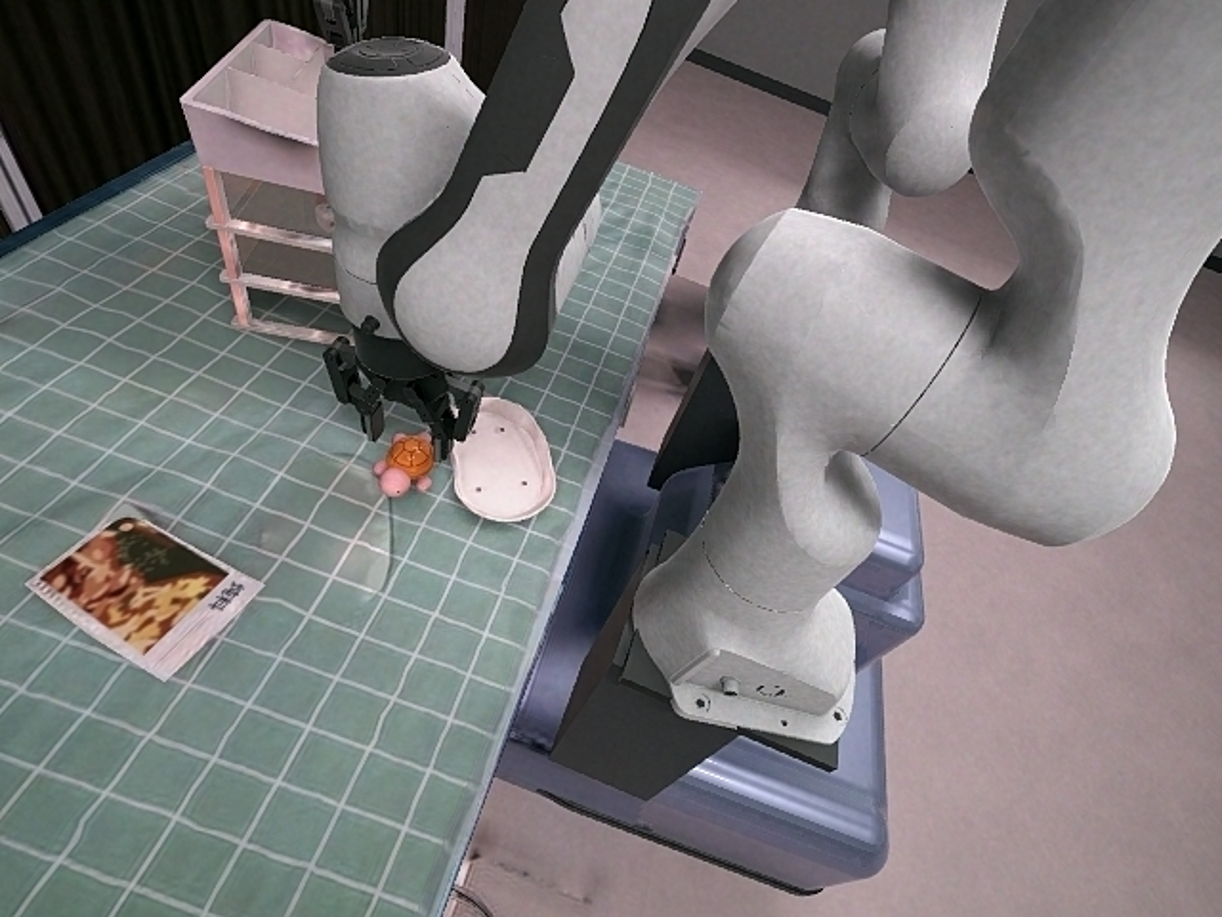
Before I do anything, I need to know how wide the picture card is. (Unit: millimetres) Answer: For the picture card, the width is 96 mm.
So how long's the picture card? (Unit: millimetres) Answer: At its longest, the picture card measures roughly 140 mm.
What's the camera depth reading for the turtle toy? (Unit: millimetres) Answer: From the viewpoint of this photo, the turtle toy is 613 mm away.
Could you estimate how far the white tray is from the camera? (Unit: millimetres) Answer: Measured from the camera, the white tray is 658 mm away.
